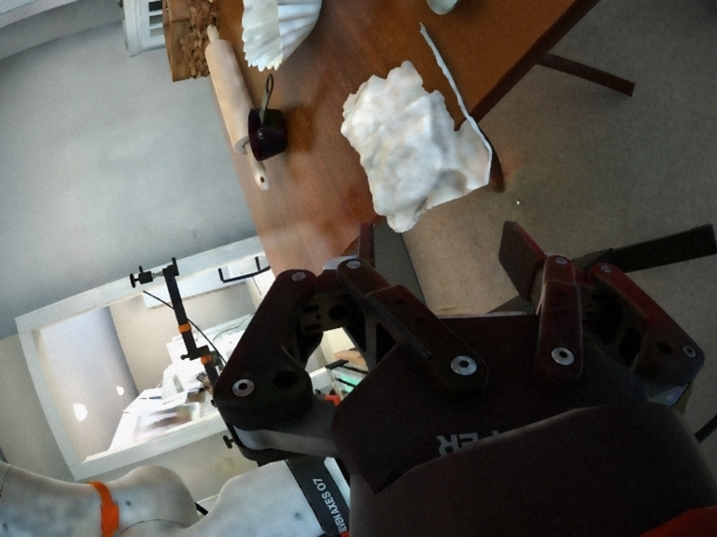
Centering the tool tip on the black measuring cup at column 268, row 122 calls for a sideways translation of 16.9cm left.
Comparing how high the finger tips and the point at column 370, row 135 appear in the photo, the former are lower.
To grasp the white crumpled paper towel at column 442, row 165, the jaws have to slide right.
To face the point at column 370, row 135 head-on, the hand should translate 3.2cm left and 2.4cm up.
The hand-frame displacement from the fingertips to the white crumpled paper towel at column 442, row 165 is 1.9cm right, 1.1cm up and 9.1cm forward.
